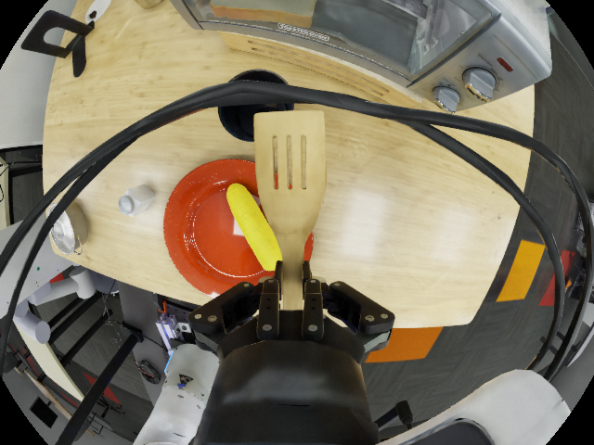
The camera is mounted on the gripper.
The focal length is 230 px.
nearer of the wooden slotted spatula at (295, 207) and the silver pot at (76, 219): the wooden slotted spatula
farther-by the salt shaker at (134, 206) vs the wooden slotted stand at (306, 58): 4 cm
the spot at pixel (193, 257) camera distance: 38 cm
